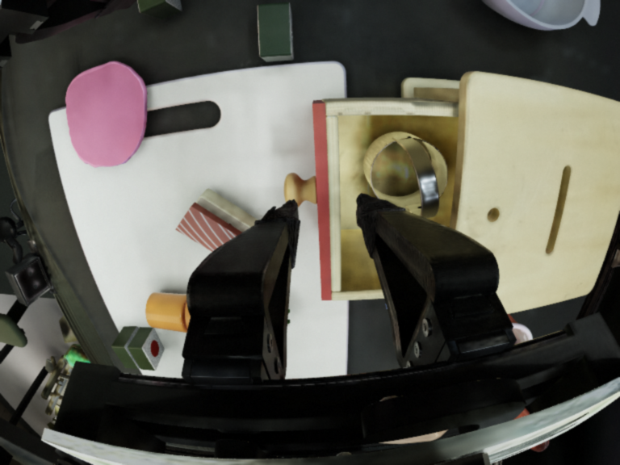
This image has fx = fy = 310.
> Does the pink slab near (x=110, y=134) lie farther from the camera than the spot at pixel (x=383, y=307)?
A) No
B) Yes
A
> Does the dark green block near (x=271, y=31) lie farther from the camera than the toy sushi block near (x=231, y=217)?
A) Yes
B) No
B
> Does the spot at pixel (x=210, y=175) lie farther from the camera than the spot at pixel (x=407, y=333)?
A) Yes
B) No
A
